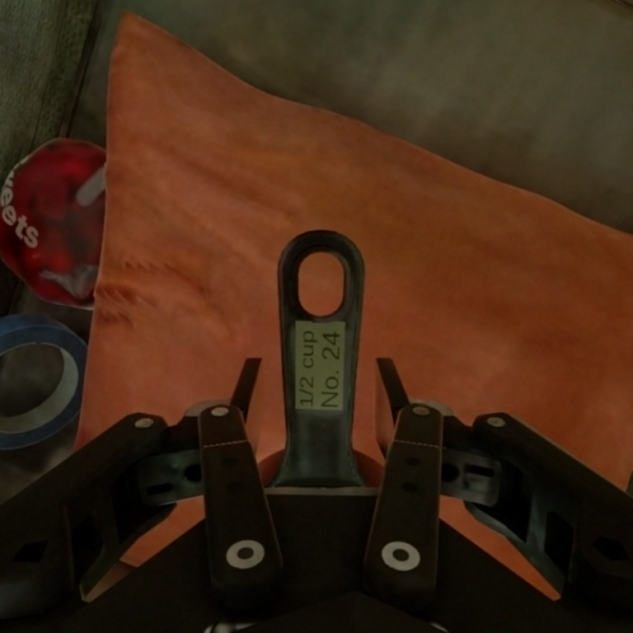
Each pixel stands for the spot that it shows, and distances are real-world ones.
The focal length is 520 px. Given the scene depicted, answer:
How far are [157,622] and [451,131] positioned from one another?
380 millimetres

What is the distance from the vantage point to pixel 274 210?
288 mm

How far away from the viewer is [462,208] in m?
0.303

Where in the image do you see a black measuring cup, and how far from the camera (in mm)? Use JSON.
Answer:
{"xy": [329, 456], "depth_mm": 167}

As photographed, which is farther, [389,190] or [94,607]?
[389,190]

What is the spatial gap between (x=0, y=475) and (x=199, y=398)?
1.092 ft

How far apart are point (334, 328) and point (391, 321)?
5.45 inches

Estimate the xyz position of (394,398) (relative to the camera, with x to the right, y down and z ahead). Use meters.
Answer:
(0.023, 0.024, 0.151)

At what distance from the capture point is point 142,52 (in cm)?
29.9

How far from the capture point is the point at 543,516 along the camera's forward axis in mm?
114

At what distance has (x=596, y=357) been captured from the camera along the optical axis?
0.984ft

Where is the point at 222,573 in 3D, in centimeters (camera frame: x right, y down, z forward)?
(-1.5, 4.0, 8.1)

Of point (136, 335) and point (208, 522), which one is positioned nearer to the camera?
point (208, 522)

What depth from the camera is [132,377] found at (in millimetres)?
296

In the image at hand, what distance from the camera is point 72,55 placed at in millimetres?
379

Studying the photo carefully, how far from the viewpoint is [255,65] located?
15.01 inches

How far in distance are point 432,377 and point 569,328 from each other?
0.084 metres

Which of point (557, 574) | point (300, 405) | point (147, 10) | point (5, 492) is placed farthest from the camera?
point (5, 492)
